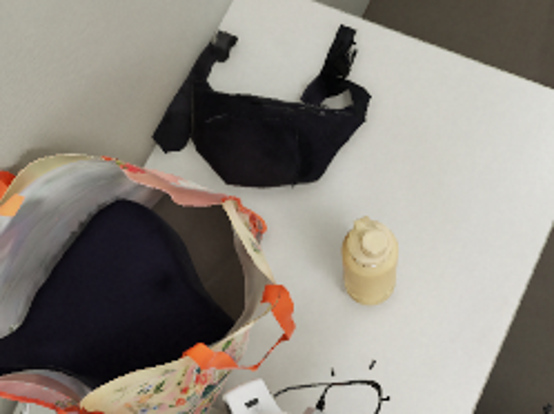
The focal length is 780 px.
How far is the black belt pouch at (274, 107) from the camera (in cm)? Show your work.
Real span ≈ 39.0 cm
Opposite edges: (164, 111), (368, 104)
Apparent span = √((368 − 164)² + (111 − 104)²) = 204 px
Distance from the camera = focal length × real span ÷ apparent span = 780 × 39.0 ÷ 204 = 149.1 cm
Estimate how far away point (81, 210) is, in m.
1.29
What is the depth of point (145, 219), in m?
1.28
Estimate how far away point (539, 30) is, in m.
2.53
